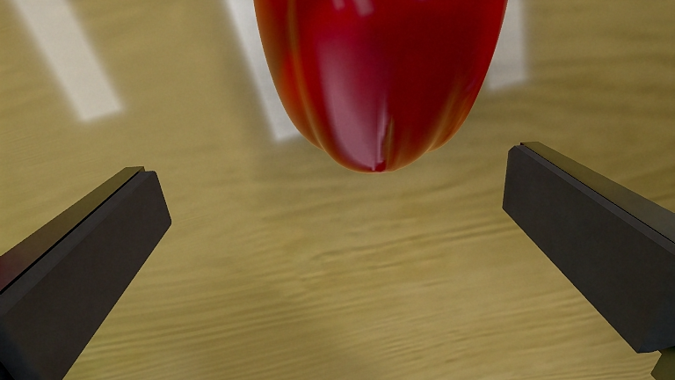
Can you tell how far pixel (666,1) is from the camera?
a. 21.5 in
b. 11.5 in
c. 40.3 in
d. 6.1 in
d. 6.1 in
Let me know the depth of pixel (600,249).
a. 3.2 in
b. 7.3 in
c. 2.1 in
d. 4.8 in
c. 2.1 in
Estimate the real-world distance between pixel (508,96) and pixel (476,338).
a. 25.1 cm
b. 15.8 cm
b. 15.8 cm
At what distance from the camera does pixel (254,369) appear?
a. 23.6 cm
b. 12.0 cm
a. 23.6 cm
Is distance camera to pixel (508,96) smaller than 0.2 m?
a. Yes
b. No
a. Yes
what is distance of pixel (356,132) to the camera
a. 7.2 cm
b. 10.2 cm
b. 10.2 cm
